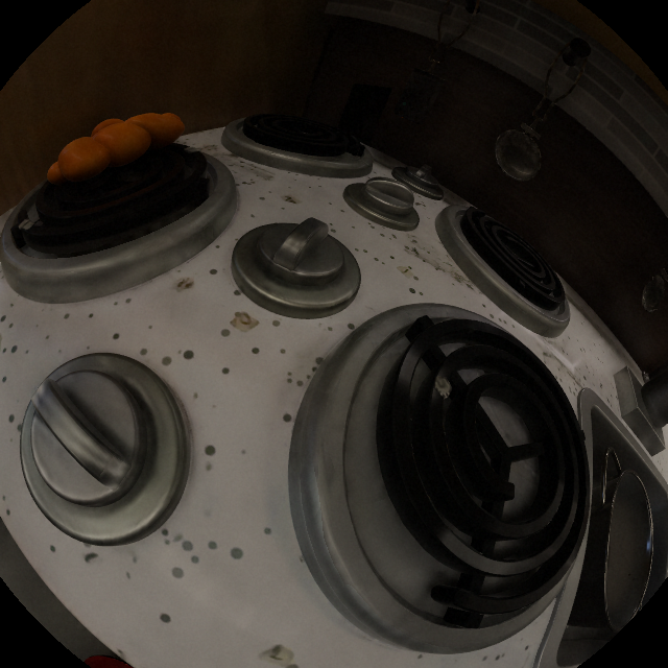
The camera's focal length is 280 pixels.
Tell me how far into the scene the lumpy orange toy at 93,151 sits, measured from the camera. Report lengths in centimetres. 7.3 cm
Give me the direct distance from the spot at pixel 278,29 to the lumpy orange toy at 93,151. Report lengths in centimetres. 22.5 cm
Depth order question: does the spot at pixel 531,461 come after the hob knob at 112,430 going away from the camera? yes
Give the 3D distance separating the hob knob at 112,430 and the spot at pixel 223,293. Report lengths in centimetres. 6.0 cm
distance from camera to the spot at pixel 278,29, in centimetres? 15.1 cm
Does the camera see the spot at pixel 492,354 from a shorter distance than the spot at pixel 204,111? yes
